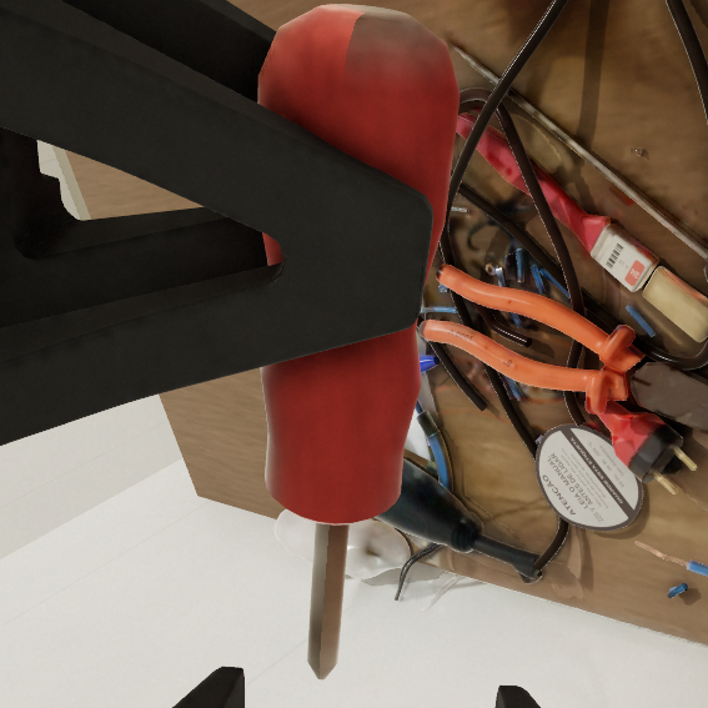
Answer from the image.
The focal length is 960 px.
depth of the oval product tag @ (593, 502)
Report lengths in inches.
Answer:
Around 23.4 inches
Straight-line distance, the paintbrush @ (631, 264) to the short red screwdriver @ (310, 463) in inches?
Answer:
Around 16.2 inches
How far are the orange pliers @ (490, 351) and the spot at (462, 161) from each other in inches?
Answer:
Around 4.4 inches
